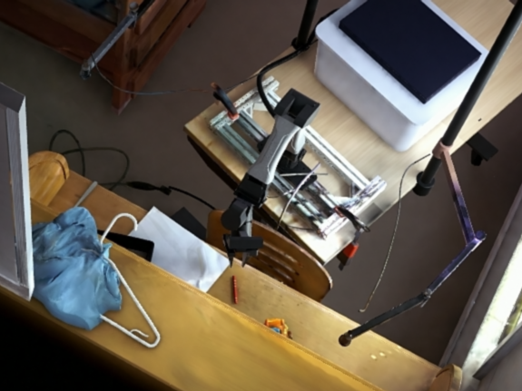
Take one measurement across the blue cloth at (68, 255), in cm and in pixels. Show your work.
True size ≈ 27.3 cm
Edge pixels: (59, 214), (84, 329)
Size in pixels = √((84 - 59)² + (329 - 214)²) = 118 px
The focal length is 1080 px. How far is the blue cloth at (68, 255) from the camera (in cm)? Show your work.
Depth = focal length × true size / size in pixels = 1080 × 27.3 / 118 = 249.9 cm
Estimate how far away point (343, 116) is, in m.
3.38
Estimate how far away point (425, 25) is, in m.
3.27
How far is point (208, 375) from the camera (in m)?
2.48
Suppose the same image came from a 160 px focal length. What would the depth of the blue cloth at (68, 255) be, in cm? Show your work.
Depth = focal length × true size / size in pixels = 160 × 27.3 / 118 = 37.0 cm
